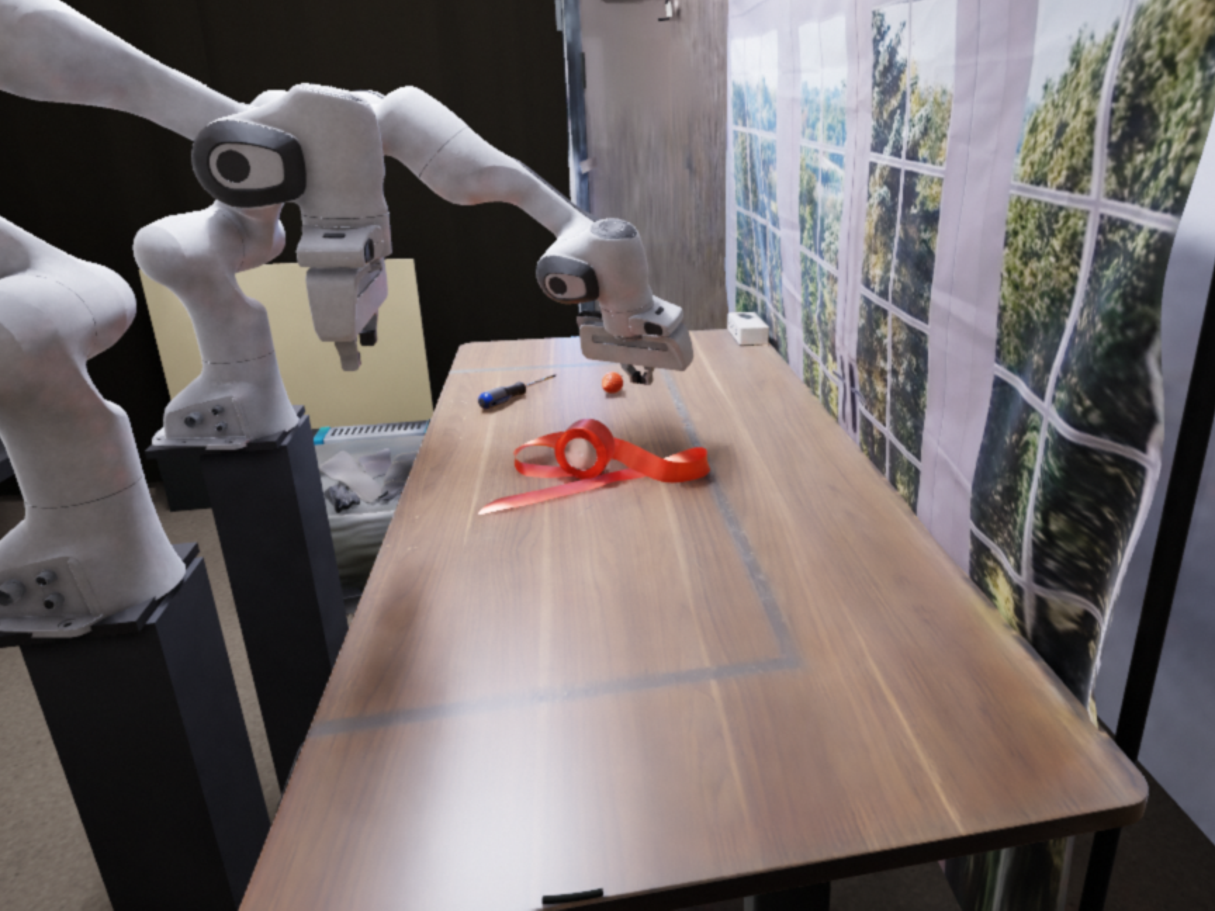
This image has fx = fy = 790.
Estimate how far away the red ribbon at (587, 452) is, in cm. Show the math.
True size: about 10.8 cm
Endpoints: (582, 419), (593, 487)
Size in the image = sqrt((593 - 582)^2 + (487 - 419)^2) = 69 px
Depth = focal length * true size / size in the image = 790 * 10.8 / 69 = 123.7 cm
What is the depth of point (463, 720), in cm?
76.7
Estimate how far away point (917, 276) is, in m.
1.05
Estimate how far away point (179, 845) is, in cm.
101.7
